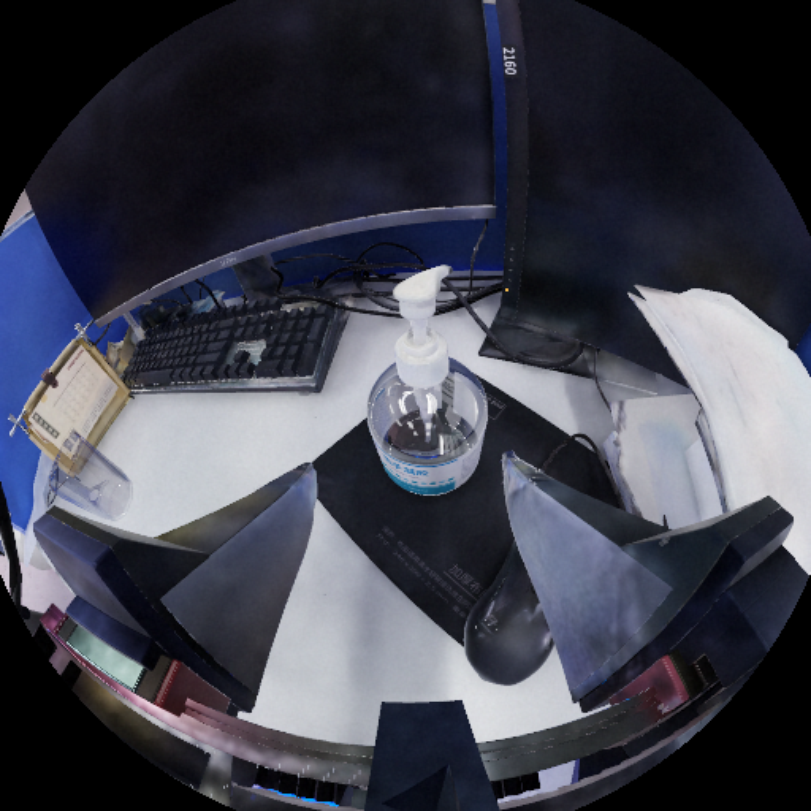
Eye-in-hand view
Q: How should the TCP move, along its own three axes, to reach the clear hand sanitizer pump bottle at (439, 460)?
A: In the gripper's frame, the offset from the fingertips to the clear hand sanitizer pump bottle at (439, 460) is 1.9 cm right, 3.9 cm down and 7.9 cm forward.
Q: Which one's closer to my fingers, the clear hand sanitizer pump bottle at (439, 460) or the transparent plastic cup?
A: The clear hand sanitizer pump bottle is the closer one.
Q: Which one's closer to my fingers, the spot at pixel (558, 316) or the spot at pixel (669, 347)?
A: The spot at pixel (669, 347) is the closer one.
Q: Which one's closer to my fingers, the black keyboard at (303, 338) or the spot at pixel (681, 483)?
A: The spot at pixel (681, 483) is the closer one.
